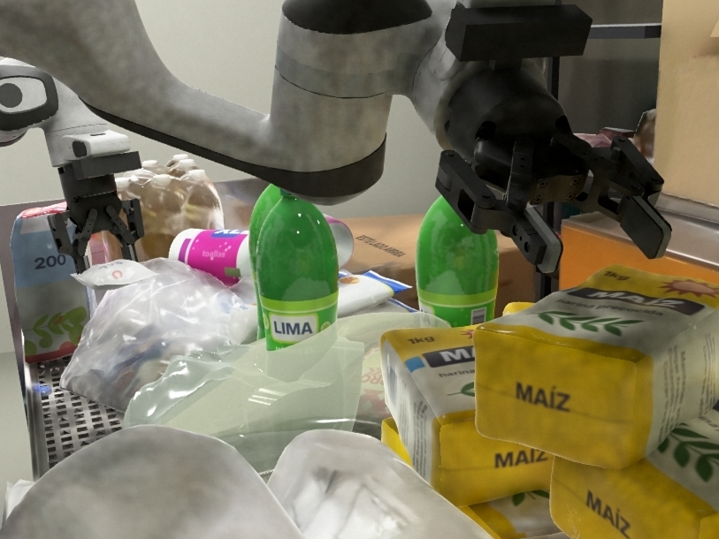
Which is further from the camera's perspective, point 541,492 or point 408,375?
point 408,375

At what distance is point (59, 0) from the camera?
2.002 feet

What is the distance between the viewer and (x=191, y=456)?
0.51 m

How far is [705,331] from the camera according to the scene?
450mm

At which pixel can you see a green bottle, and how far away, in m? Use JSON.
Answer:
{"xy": [286, 301], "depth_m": 0.999}

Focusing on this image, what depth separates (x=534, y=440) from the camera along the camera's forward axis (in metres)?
0.44

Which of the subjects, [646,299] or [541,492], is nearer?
[646,299]

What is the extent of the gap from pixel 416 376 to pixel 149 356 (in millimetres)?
754

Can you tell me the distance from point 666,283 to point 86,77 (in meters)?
0.45

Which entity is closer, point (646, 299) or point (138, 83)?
point (646, 299)

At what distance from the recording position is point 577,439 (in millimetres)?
419

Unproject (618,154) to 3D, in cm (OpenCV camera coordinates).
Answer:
(17.1, -7.6, 55.9)

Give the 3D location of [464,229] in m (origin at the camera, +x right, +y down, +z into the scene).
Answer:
(0.123, -0.047, 0.986)

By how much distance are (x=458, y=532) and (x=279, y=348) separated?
61.2 cm

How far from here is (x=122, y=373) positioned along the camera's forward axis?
47.98 inches

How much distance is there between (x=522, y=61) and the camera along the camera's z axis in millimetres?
590

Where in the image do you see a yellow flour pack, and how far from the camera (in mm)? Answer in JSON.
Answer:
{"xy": [594, 398], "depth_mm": 408}

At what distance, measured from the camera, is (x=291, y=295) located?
3.266 feet

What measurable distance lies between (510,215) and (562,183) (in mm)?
58
